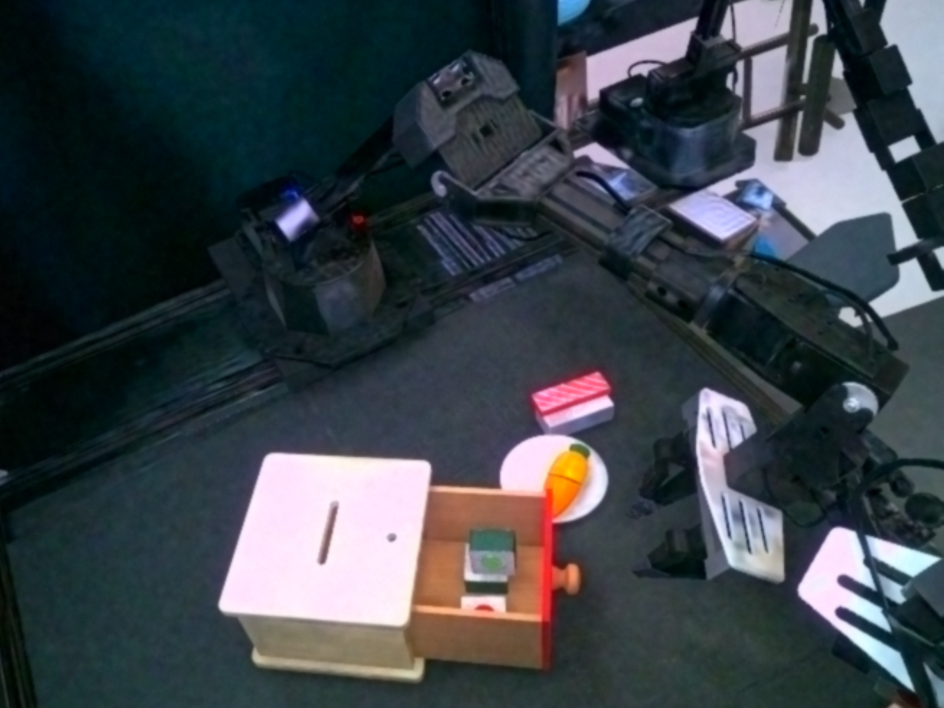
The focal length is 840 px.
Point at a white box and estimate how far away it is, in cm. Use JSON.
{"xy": [327, 603], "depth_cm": 63.9}
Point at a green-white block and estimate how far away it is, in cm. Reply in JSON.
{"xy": [495, 554], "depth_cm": 68.8}
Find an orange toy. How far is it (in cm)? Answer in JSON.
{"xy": [574, 463], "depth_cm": 78.1}
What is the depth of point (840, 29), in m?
0.79
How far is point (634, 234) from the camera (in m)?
0.56
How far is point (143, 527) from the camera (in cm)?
84.5
